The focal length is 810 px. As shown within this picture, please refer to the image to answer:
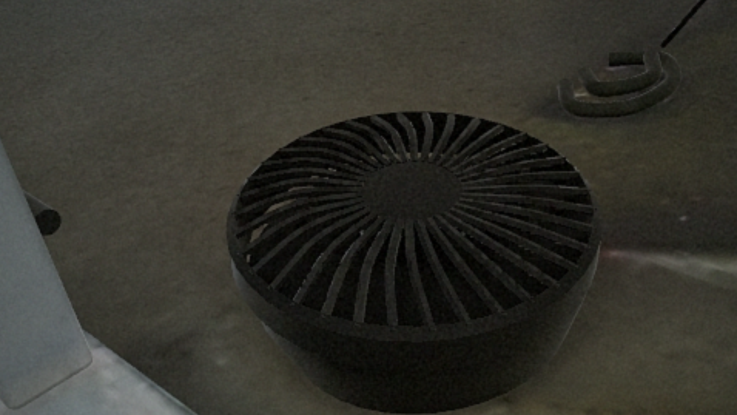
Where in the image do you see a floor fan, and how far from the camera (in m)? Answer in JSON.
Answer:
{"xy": [406, 276], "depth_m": 0.436}

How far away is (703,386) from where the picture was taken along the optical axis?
409 mm

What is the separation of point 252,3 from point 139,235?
1.934 ft

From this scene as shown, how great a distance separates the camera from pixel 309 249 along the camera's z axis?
415 mm

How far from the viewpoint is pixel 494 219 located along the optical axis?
42.5 centimetres

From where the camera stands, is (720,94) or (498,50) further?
(498,50)

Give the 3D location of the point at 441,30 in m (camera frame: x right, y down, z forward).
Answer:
(0.083, -0.202, 0.929)

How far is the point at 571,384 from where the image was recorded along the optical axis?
425mm

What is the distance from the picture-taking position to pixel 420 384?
39.6cm

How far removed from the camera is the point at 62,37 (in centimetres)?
112.6

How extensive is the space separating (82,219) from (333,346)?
13.95 inches

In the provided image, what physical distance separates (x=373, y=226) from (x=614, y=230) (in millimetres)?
198

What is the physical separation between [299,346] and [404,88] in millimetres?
443

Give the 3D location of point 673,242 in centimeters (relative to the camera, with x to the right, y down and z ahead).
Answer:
(19.5, 2.3, 51.7)

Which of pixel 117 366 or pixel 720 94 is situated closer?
pixel 117 366

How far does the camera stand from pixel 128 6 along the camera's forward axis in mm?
1216

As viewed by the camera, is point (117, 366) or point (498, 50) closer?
point (117, 366)

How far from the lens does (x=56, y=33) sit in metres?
1.151
